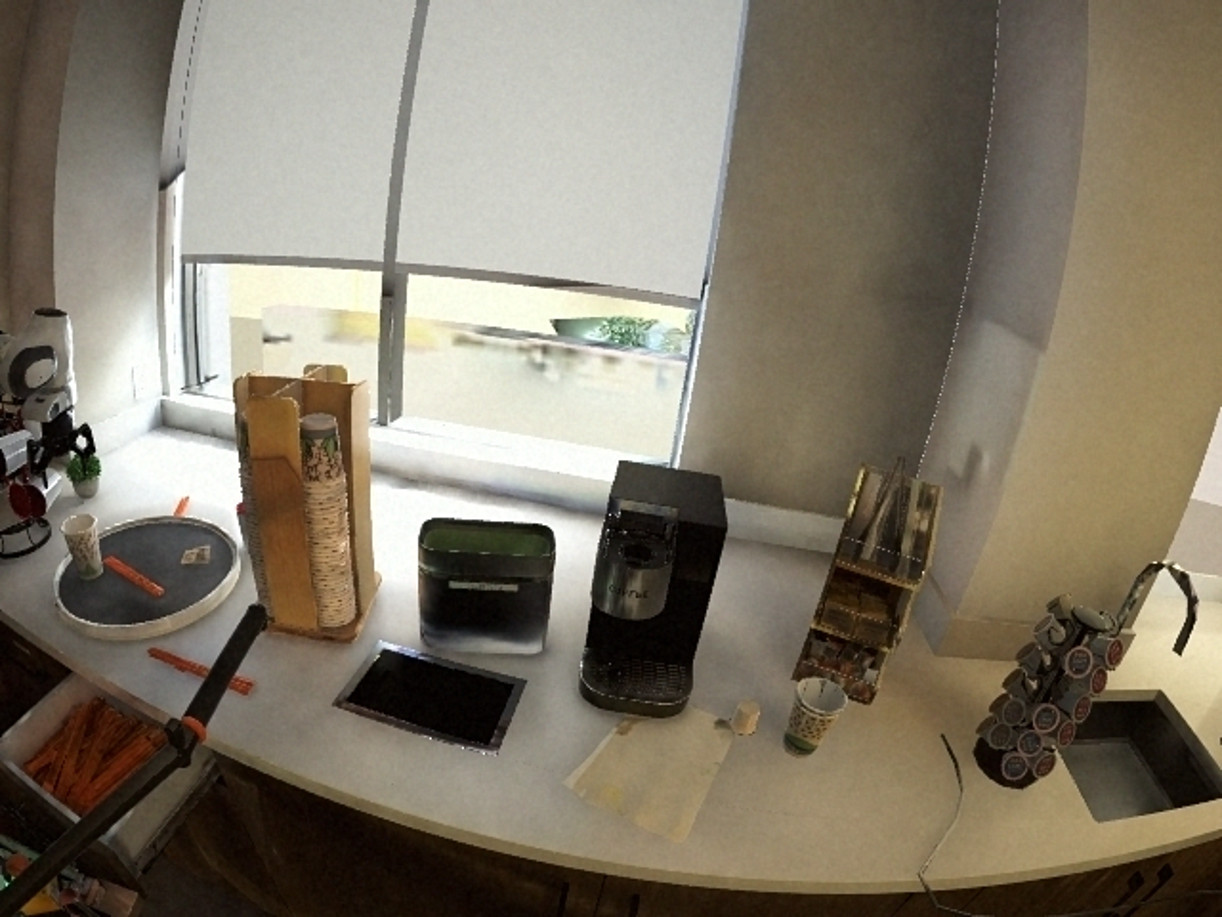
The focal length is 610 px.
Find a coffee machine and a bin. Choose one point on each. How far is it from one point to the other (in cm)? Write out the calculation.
Coffee machine: at (676, 554), depth ≈ 97.9 cm
Bin: at (472, 595), depth ≈ 100.7 cm
Gap across the image ≈ 35.5 cm
Depth gap = 100.7 − 97.9 = 2.8 cm
Straight-line distance = √(gap across the image² + depth gap²) = √(35.5² + 2.8²) = 35.6 cm
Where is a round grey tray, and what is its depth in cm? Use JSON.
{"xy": [79, 606], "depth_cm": 85.6}
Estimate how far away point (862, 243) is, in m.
1.342
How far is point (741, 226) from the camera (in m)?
1.371
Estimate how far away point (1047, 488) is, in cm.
104.3
